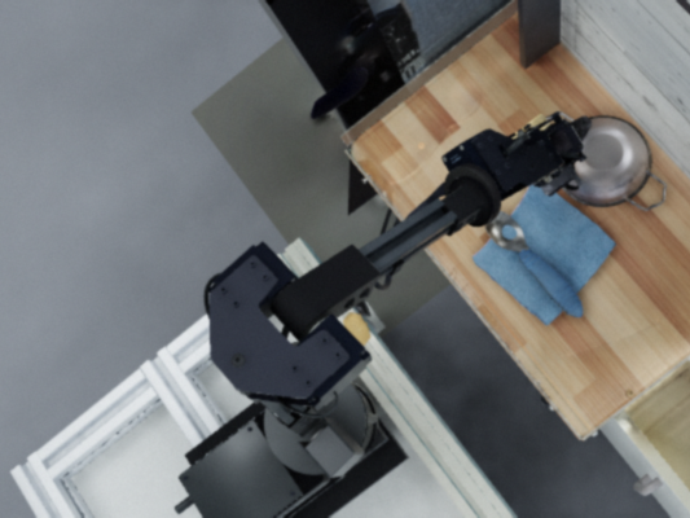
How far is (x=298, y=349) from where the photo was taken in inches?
21.61

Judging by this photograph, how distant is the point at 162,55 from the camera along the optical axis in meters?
1.656

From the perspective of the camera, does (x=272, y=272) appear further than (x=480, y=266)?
No

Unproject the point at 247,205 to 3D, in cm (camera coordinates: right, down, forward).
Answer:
(-16.6, -9.2, 156.0)

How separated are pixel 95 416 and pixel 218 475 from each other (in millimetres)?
203

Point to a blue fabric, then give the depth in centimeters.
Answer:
[537,216], 92.2 centimeters

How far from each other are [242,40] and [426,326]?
0.610m

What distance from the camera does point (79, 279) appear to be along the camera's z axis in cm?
160.5

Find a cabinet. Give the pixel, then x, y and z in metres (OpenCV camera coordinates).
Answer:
[633, 443], at (0.298, 0.190, 0.942)

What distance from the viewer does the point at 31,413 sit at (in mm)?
1575

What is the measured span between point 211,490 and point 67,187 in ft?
3.021

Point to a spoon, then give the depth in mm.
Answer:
(562, 290), 889 mm

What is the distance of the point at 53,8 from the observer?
172.8cm

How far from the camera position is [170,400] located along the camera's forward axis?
0.994 m

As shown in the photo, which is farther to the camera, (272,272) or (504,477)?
(504,477)

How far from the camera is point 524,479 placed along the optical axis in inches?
54.01

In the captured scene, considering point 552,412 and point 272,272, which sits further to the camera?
point 552,412

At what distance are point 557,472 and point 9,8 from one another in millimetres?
1305

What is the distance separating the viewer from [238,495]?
0.873m

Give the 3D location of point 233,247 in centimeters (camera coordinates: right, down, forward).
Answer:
(-18.9, -1.9, 155.1)
